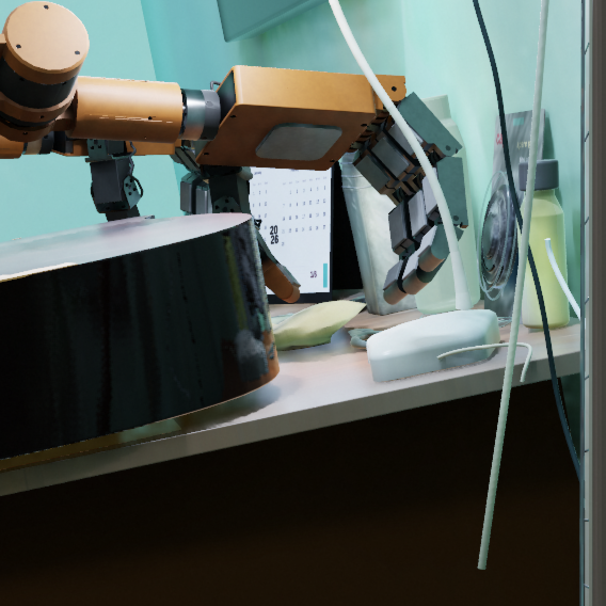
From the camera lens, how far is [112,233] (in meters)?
1.446

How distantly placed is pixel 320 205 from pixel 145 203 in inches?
58.53

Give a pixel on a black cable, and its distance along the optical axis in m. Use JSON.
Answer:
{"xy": [511, 176], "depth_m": 1.195}

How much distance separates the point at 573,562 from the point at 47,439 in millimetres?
441

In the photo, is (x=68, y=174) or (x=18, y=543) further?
(x=68, y=174)

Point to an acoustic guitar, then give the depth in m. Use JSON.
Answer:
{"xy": [155, 318], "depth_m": 1.250}

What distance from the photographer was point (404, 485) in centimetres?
138.5

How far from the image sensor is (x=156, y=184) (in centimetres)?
347.7

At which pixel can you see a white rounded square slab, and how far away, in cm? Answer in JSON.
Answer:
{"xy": [410, 340], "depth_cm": 133.6}

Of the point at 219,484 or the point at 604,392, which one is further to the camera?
the point at 219,484

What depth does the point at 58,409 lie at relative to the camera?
1.229 meters

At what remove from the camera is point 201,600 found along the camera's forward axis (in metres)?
1.361

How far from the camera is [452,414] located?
4.557 ft

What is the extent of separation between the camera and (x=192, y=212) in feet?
6.669

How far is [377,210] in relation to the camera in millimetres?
1765

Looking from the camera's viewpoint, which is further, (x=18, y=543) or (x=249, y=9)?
(x=249, y=9)

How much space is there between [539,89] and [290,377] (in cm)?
46.1

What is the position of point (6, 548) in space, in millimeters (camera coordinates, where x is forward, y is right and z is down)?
(1333, -218, 181)

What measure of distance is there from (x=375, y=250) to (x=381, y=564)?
1.500 ft

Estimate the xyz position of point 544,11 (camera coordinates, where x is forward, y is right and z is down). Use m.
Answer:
(1.059, 0.142, -0.171)
